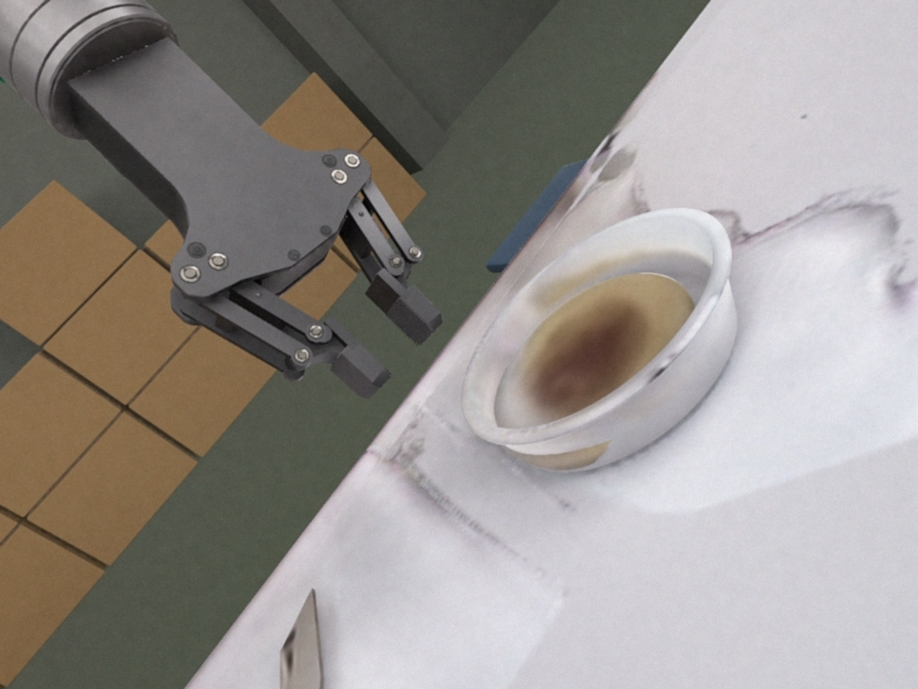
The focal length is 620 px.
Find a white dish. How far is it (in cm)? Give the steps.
Pixel: (677, 382)
Endpoints: (490, 442), (731, 249)
Span in the image = √((731 - 490)² + (442 - 249)²) = 309 px
Physical span ≈ 11.0 cm
Depth = focal length × physical span / span in the image = 620 × 11.0 / 309 = 22.1 cm
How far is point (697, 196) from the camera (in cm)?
31.0
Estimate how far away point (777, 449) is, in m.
0.184
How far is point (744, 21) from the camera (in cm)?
41.7
